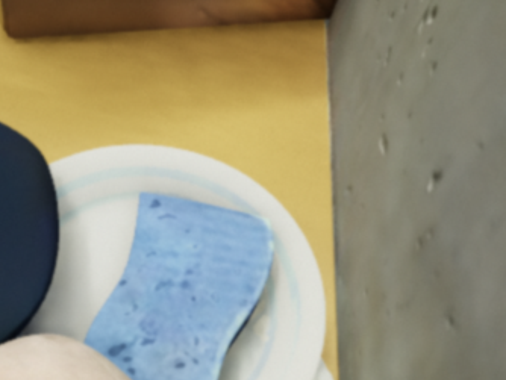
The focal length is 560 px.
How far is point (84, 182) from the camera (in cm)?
27.7
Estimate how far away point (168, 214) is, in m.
0.269
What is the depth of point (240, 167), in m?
0.372
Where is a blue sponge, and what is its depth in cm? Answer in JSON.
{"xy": [205, 289], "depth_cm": 25.3}
